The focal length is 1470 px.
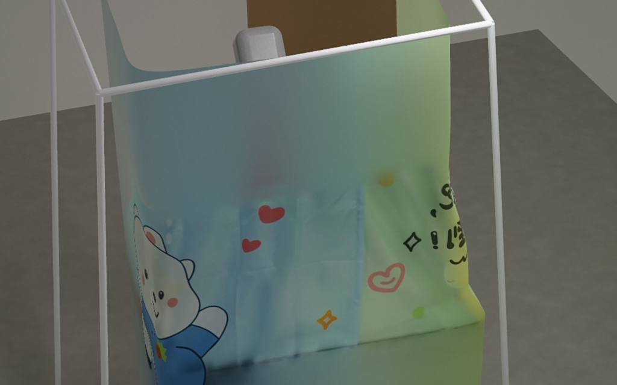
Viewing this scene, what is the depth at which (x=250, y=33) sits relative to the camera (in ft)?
14.831

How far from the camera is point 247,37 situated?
14.813 ft

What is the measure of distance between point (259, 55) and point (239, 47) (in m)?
0.068

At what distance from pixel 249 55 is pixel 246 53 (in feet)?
0.040

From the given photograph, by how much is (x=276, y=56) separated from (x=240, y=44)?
117mm

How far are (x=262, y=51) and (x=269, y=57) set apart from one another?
1.08 inches

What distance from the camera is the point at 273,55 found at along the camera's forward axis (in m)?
4.521

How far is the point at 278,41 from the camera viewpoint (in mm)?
4538

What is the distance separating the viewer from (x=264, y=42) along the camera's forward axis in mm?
4522

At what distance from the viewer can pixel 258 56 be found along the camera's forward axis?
4.510m

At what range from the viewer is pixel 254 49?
451.2 centimetres

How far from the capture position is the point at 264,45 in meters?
4.521

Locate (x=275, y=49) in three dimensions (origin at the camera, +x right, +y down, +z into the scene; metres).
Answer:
(-0.103, -0.444, 4.526)

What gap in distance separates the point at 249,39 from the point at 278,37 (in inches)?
3.66

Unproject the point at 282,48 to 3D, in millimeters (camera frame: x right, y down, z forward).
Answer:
(-81, -447, 4542)

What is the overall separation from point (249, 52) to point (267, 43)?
67 mm

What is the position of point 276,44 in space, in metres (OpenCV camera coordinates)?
(-0.100, -0.457, 4.530)
